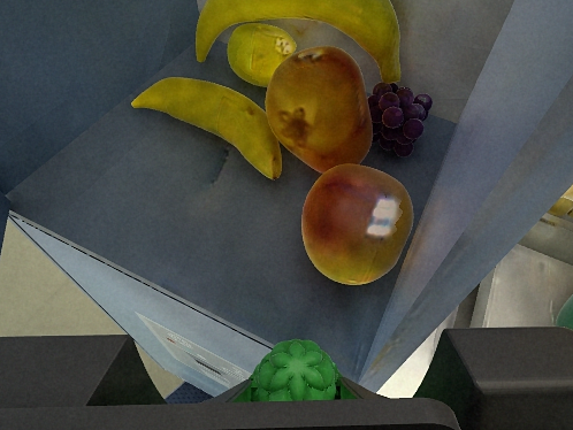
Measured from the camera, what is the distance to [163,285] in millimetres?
243

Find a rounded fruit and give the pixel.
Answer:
(327,104)

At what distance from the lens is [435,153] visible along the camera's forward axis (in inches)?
12.07

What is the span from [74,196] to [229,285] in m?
0.130

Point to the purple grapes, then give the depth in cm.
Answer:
(403, 120), 27.9 cm

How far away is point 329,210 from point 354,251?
0.024m

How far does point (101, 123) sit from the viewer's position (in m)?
0.322

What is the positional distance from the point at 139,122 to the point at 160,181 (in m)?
0.067

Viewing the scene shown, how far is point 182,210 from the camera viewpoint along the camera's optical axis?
27.4 cm

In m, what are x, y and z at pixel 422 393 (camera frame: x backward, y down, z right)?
(-0.061, 0.028, 0.022)

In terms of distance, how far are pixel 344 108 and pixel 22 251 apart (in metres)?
1.411

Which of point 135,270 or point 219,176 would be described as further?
point 219,176

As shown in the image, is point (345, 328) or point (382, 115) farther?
point (382, 115)

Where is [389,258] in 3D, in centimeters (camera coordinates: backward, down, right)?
(-20.0, 2.2, 5.4)

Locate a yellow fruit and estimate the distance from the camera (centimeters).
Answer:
(176,96), 29.8 centimeters

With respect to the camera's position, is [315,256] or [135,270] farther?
[135,270]

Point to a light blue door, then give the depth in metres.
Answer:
(190, 342), 0.339 metres

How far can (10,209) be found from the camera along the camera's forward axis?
0.900 feet

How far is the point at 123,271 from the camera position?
0.257 meters

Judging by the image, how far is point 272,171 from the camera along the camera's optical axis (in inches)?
10.18

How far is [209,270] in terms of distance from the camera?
0.248 metres
